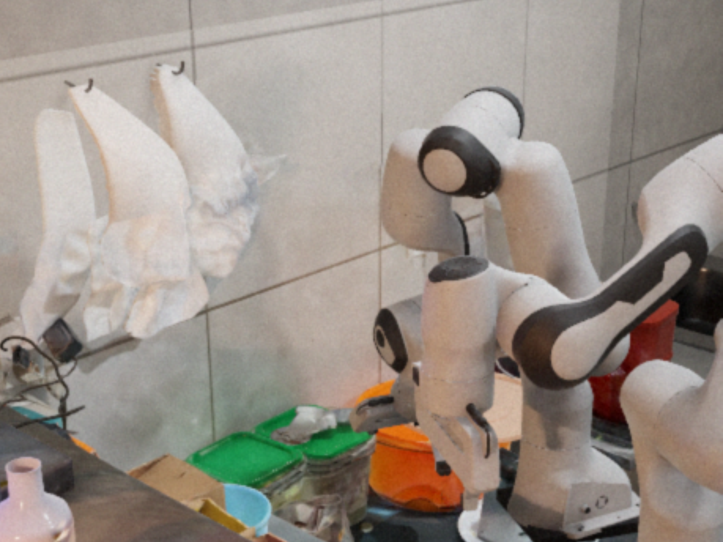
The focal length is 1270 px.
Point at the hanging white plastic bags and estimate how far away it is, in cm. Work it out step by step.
Position in the image: (155, 248)
Opposite edges: (102, 91), (115, 329)
Apparent size = sqrt((115 - 102)^2 + (329 - 91)^2) = 238 px
Real size: about 37.1 cm
Distance = focal length * real size / apparent size = 1270 * 37.1 / 238 = 198.0 cm
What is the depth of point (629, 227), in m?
3.26
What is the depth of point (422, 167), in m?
1.81
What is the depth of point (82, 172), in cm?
192.3
